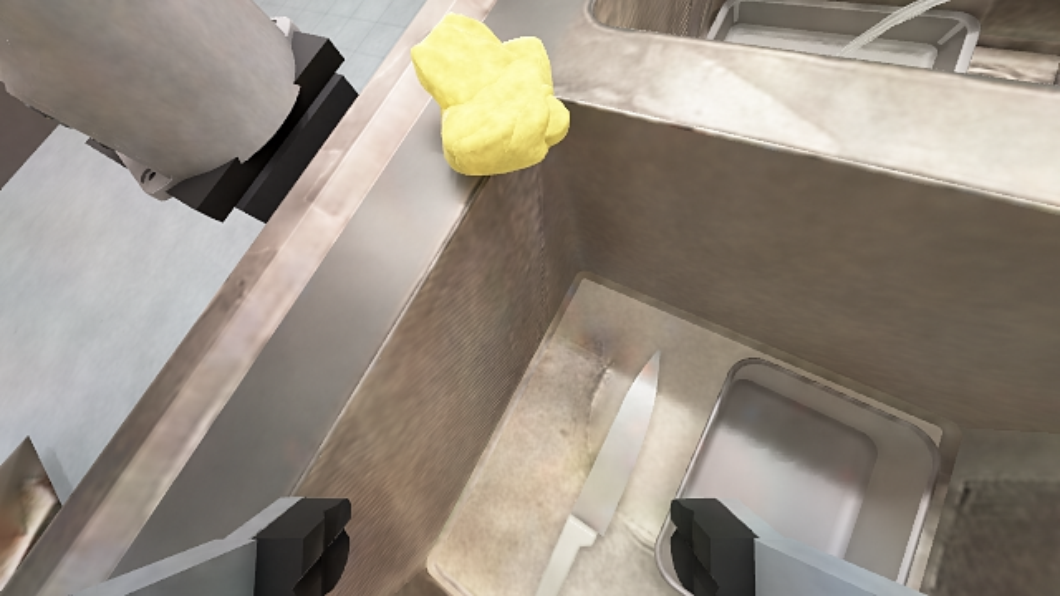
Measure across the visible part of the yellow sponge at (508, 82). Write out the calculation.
Real span ≈ 6.9 cm
Edge pixels: (440, 106), (549, 68)
Span in the image = √((549 − 440)² + (106 − 68)²) = 115 px
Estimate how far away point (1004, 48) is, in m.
0.438
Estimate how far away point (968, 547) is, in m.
0.291
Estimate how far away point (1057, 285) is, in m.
0.164
